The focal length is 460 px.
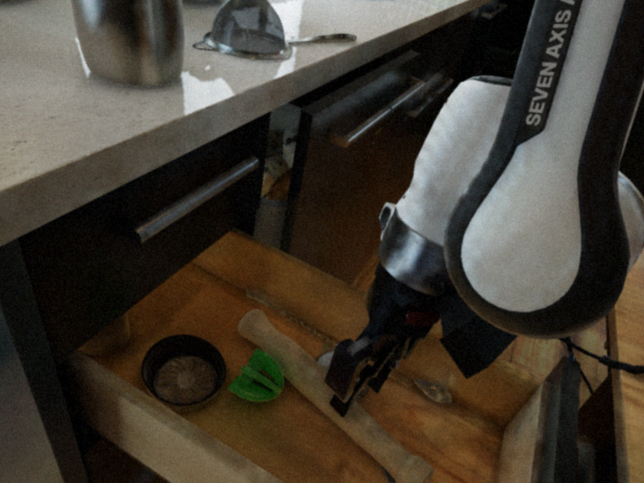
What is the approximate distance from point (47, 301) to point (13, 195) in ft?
0.377

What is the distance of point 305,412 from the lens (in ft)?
1.769

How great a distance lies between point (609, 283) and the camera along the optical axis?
23.3 centimetres

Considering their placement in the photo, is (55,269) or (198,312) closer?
(55,269)

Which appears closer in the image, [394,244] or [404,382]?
[394,244]

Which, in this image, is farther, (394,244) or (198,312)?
(198,312)

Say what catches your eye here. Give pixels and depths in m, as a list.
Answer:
- mesh strainer [246,32]: 0.509 m
- small round black bowl [159,351]: 0.542 m
- green utensil [252,371]: 0.504 m

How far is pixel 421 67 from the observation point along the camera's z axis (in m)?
1.097

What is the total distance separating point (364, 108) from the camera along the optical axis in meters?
0.680

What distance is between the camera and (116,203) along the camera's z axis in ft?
1.239

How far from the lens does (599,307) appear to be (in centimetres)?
24.0

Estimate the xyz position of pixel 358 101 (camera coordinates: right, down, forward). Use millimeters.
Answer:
(52, -196, 648)

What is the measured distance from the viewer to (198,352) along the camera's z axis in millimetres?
564

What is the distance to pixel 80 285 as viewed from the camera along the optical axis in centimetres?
38.1

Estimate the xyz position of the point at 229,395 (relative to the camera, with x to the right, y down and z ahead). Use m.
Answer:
(-0.107, 0.179, 0.539)

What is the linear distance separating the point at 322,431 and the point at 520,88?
1.378ft

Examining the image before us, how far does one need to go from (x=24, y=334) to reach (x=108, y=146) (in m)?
0.156

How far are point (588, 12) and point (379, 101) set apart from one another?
0.521 meters
